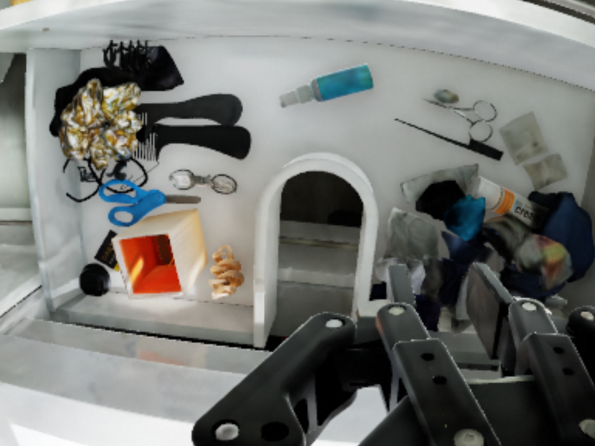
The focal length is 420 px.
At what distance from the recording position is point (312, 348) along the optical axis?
0.338ft

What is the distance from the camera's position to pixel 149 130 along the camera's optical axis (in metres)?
0.47

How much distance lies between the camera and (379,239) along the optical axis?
484 millimetres

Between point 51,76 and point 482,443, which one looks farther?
point 51,76

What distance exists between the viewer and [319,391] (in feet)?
0.39

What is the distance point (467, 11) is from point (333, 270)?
0.39m

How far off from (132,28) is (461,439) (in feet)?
1.43

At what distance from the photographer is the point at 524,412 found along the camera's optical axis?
0.241ft

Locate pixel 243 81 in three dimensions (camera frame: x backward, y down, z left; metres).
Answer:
(-0.457, -0.160, 0.062)

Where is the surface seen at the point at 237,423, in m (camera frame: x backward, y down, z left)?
(-0.079, 0.040, 0.013)

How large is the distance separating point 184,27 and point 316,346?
383mm

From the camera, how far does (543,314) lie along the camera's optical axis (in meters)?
0.11

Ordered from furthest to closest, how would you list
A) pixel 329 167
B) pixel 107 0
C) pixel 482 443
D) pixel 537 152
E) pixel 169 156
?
1. pixel 169 156
2. pixel 537 152
3. pixel 329 167
4. pixel 107 0
5. pixel 482 443

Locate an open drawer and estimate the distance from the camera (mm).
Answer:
[484, 34], 298 mm

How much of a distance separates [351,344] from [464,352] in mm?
385

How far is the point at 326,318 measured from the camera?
11.7 centimetres

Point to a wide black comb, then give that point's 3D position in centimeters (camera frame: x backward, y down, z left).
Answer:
[235, 147], at (-46.7, -8.5, 6.9)

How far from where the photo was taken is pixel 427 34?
0.34 metres

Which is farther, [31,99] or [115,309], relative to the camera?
[115,309]
